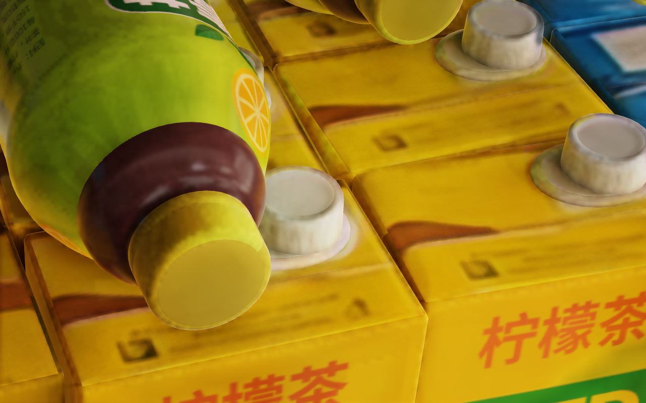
Q: Judging by depth only, is the spot at pixel 178,283 nearer to the viewer than the spot at pixel 273,25? Reply YES or NO.
A: YES.
Q: i need the depth for the spot at pixel 20,282
Report lengths in mm. Just the number.
A: 410
Q: Distance of the spot at pixel 308,2 from the lens, in mm? Just the number.
A: 506
Q: How far off is the spot at pixel 331,182 from whoever took this picture, in mm? Just the number.
A: 431
Q: Is the spot at pixel 449,277 more distant from the camera than 600 mm? Reply YES or NO.
A: NO.
